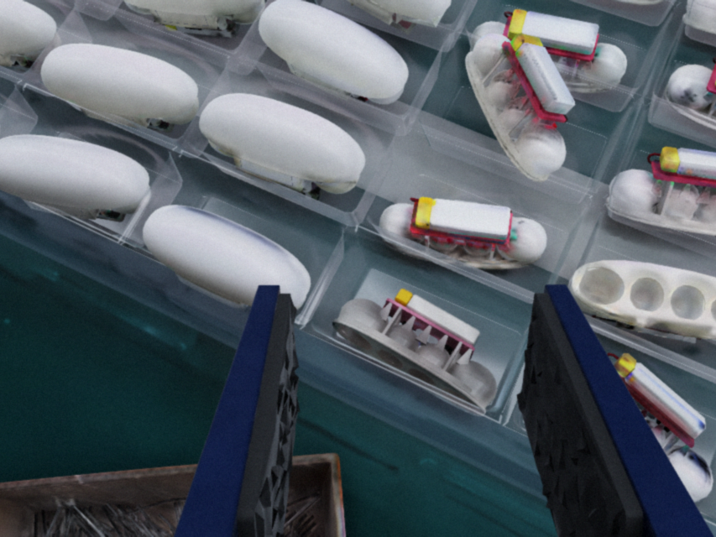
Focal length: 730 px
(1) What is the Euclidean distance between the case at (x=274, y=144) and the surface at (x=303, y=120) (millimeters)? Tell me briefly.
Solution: roughly 13mm
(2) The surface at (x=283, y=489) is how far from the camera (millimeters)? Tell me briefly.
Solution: That's 110mm.
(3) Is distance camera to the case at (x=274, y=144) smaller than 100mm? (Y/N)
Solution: N
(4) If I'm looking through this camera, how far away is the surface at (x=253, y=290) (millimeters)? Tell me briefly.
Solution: Roughly 237mm.
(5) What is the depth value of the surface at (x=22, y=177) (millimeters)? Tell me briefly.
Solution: It's 256mm away.
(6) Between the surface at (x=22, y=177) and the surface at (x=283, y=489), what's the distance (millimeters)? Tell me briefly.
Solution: About 192mm.
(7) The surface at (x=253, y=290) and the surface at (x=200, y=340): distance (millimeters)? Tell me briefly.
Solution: It's about 55mm.
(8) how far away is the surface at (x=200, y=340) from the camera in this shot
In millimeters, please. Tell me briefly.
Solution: About 280mm from the camera.
